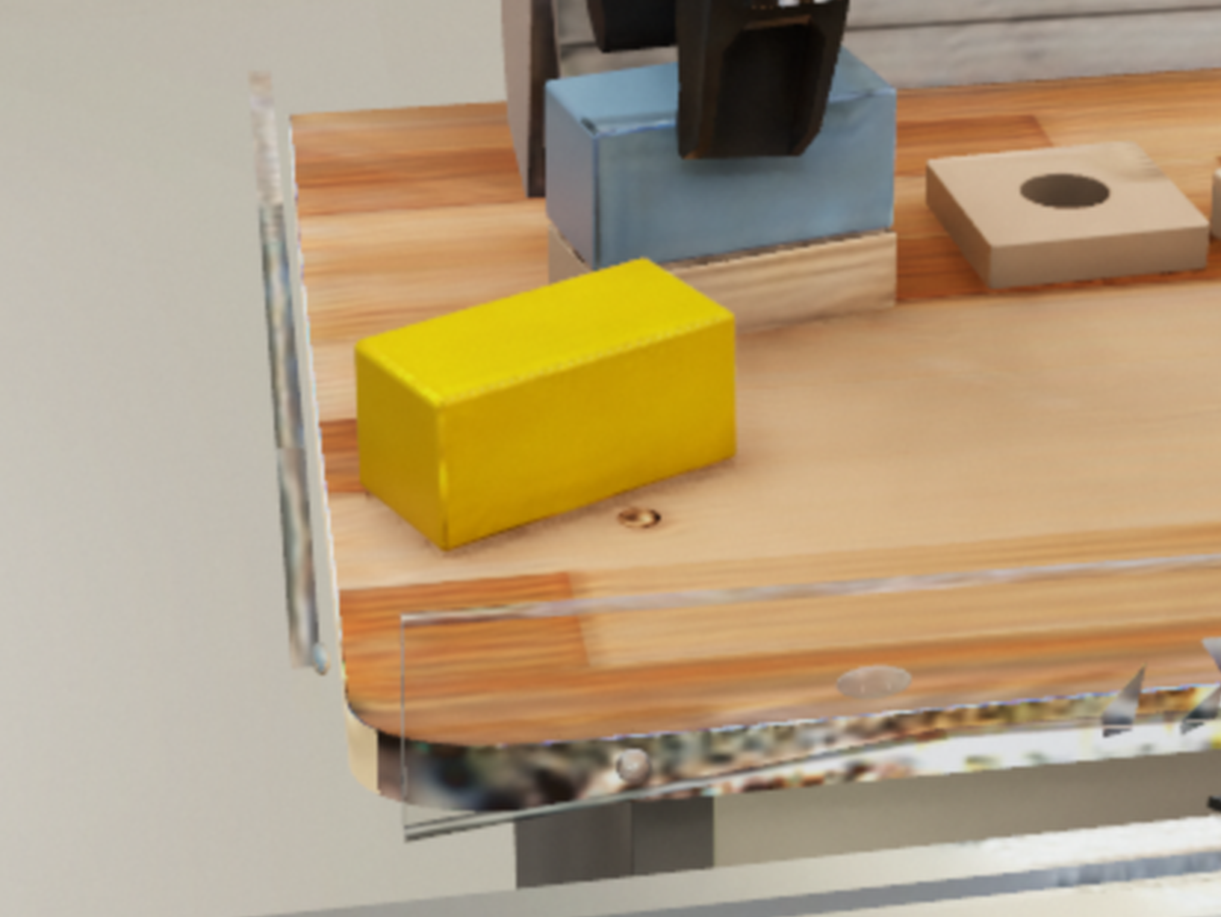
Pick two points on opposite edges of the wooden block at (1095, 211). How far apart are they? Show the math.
Actual size ≈ 4.9 cm
Opposite edges: (941, 226), (1190, 202)
Size in the image = √((1190 - 941)² + (226 - 202)²) = 250 px
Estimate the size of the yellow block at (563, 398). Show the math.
Actual size ≈ 6.6 cm
Opposite edges: (360, 458), (734, 349)
Size in the image = √((734 - 360)² + (458 - 349)²) = 390 px
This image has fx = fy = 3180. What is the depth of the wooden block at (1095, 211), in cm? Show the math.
Distance from the camera = focal length · actual size / size in the image = 3180 · 4.9 / 250 = 62.3 cm
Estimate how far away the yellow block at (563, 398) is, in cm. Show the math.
Distance from the camera = focal length · actual size / size in the image = 3180 · 6.6 / 390 = 53.8 cm
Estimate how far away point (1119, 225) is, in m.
0.614
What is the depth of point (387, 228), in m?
0.646
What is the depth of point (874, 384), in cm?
57.7
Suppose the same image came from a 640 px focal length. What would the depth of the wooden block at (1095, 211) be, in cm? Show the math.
Distance from the camera = focal length · actual size / size in the image = 640 · 4.9 / 250 = 12.5 cm
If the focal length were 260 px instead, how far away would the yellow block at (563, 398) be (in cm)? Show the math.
Distance from the camera = focal length · actual size / size in the image = 260 · 6.6 / 390 = 4.4 cm
